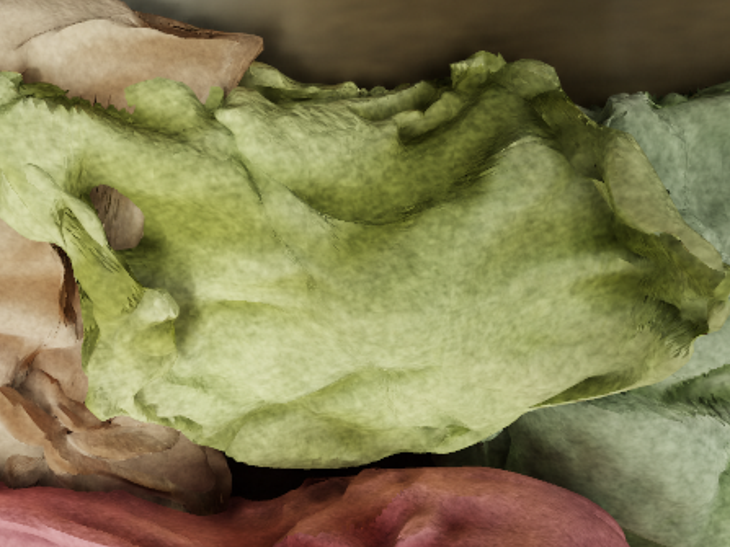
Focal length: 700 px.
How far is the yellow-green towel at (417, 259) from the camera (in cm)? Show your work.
True span ≈ 15.6 cm
Edge pixels: (73, 273), (715, 247)
Span in the image = √((715 - 73)² + (273 - 247)²) = 643 px
Depth = focal length × true span / span in the image = 700 × 15.6 / 643 = 17.0 cm
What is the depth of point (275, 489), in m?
0.277
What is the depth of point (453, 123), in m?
0.190
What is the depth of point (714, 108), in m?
0.191
